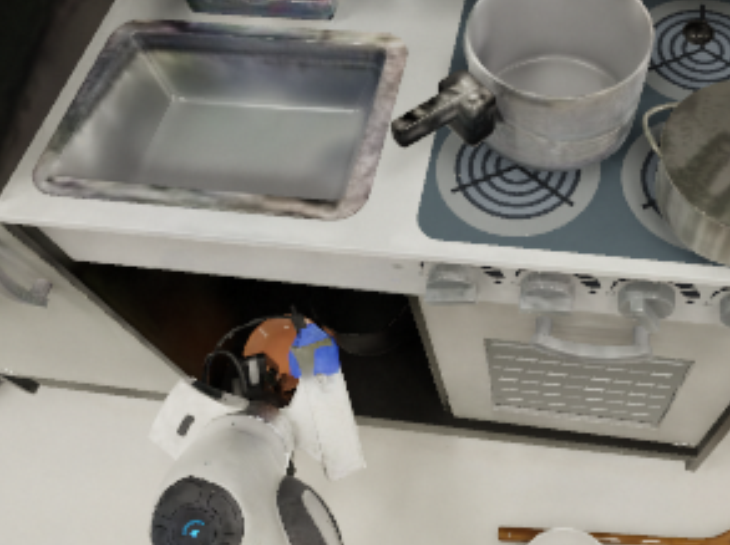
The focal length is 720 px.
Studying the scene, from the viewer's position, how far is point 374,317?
0.956m

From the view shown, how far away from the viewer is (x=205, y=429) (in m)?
0.687

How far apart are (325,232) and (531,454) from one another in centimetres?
54.1

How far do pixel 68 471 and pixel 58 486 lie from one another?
20 mm

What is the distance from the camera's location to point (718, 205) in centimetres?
39.1

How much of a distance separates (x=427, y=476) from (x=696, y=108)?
0.634 meters

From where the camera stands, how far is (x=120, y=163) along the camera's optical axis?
0.621m

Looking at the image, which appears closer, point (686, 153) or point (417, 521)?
point (686, 153)

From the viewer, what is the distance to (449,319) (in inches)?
24.31

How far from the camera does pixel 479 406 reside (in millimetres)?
819

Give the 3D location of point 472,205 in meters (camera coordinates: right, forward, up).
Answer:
(0.077, 0.492, 0.047)

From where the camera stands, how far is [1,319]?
82.0 cm

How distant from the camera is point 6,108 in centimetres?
57.0

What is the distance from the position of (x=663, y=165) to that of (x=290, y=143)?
32.0 cm

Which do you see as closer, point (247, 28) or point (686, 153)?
point (686, 153)

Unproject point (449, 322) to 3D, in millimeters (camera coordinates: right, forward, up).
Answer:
(77, 622, -42)

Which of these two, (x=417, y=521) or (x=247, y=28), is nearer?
(x=247, y=28)
